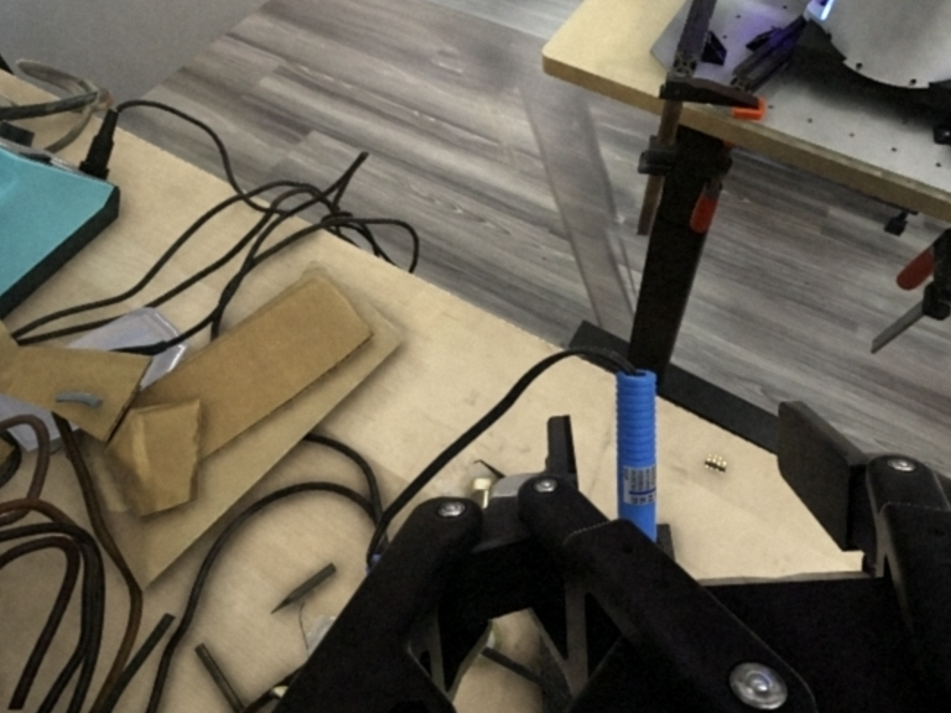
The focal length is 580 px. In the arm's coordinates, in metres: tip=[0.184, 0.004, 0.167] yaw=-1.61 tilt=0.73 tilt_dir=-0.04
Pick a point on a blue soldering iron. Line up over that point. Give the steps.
Blue soldering iron: pixel (636, 454)
Where the gripper would land: (638, 497)
Offset right in the image ≈ -0.001 m
Offset up in the image ≈ 0.015 m
Image right, in the arm's axes = (cos(yaw), sin(yaw)) = (cos(-1.61), sin(-1.61)) = (-0.039, -0.999)
Image up, in the arm's axes = (-sin(yaw), cos(yaw)) = (0.999, -0.039)
Move = offset right · image right + offset up · image up = -0.001 · (-0.039, -0.999) + 0.015 · (0.999, -0.039) = (0.015, 0.000) m
New position = tip + move = (0.184, 0.004) + (0.015, 0.000) = (0.199, 0.004) m
Distance to move = √(0.015² + 0.000²) = 0.015 m
Lined up before moving (within 0.02 m)? 0.015 < 0.02, so yes
